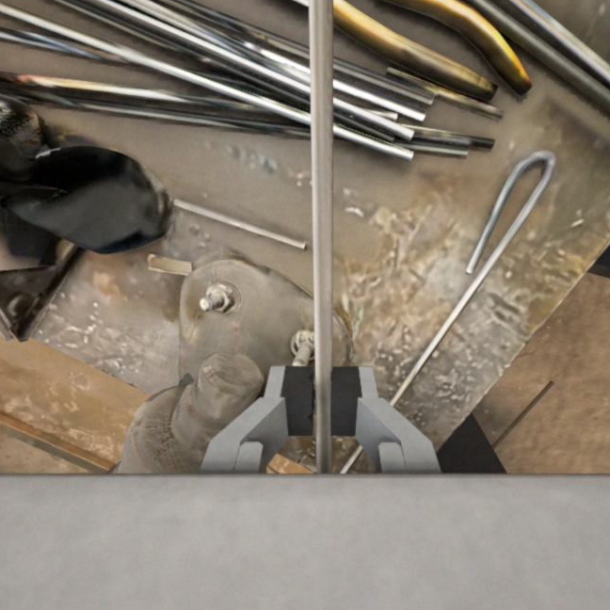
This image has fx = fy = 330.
Which is further off, the steel rod near <280, 90> or the point at <49, 127>? -> The point at <49, 127>
I want to know how far the triangular metal bracket near <20, 294> is from the steel rod near <280, 90>. Use inches. -> 9.5 in
Find out if the triangular metal bracket near <20, 294> is farther than 7 in from the camera -> Yes
Answer this for the image: the point at <477, 64> closer to the camera than the point at <202, 139>? -> Yes
